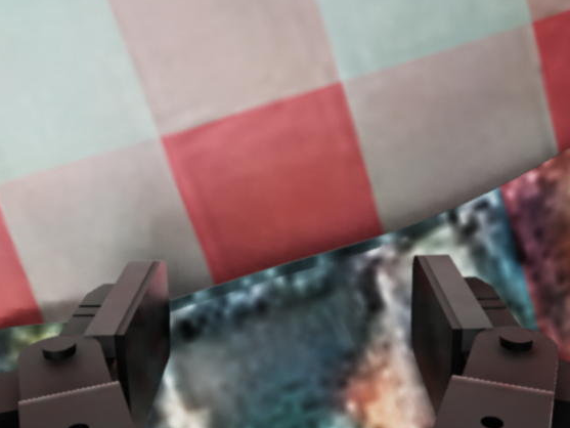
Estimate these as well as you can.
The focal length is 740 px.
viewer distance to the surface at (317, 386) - 159 millimetres.
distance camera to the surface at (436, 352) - 132 millimetres.
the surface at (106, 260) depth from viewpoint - 170 millimetres.
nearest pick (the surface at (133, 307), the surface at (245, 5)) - The surface at (133, 307).
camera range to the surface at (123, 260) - 170 millimetres.
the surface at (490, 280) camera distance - 162 millimetres.
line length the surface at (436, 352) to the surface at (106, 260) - 79 millimetres.
